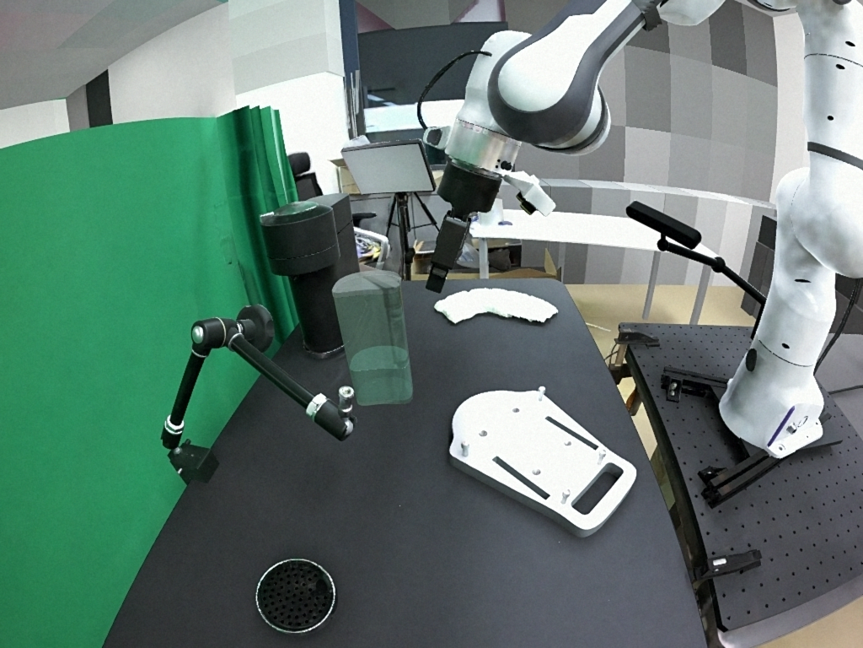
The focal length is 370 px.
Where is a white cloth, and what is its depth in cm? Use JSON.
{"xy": [531, 307], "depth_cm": 84.0}
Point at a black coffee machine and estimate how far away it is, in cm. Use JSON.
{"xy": [313, 238], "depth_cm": 60.3}
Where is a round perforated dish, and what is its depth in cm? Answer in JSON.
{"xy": [323, 623], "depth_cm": 27.2}
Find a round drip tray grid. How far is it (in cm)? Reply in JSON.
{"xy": [270, 607], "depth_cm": 28.0}
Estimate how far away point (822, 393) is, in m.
0.457
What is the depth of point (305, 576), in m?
0.317
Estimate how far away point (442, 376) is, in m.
0.672
